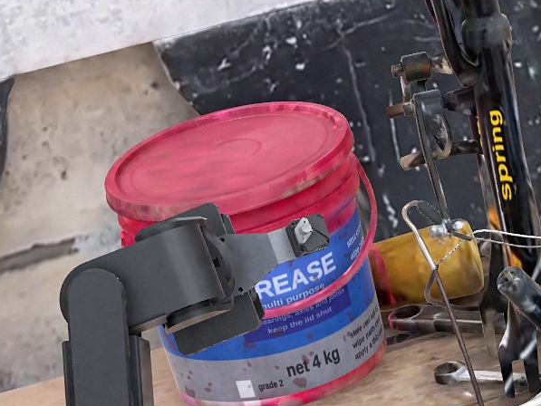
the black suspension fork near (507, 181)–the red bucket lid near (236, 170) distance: 0.9 feet
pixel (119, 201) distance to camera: 11.4 feet
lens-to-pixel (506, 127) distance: 10.8 feet
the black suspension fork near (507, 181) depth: 10.9 feet
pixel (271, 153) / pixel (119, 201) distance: 0.4 feet
